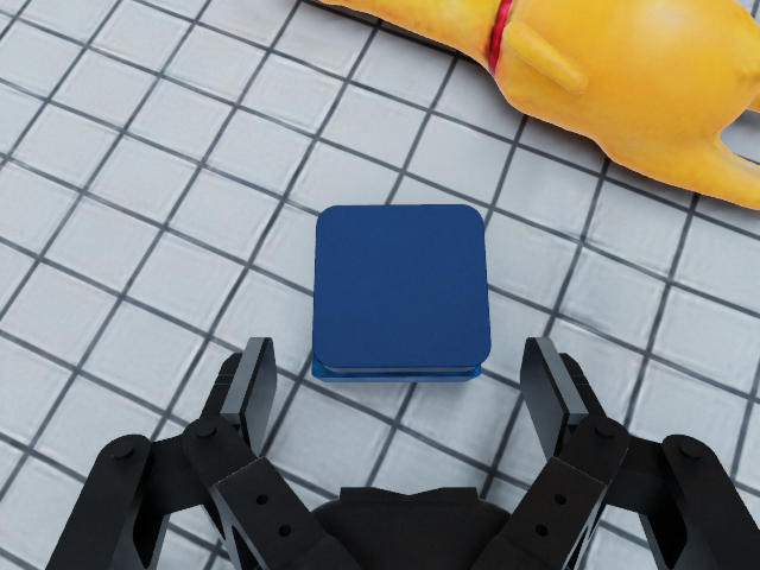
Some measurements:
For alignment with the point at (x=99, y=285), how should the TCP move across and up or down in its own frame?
left by 141 mm and down by 12 mm
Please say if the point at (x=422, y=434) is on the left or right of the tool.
right
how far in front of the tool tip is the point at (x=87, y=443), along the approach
approximately 13 mm
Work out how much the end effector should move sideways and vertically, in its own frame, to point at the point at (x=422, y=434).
right by 12 mm and down by 59 mm
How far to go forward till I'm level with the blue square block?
approximately 23 mm
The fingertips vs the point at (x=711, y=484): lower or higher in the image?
higher
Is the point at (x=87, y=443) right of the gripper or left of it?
left
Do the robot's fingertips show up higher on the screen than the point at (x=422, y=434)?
yes
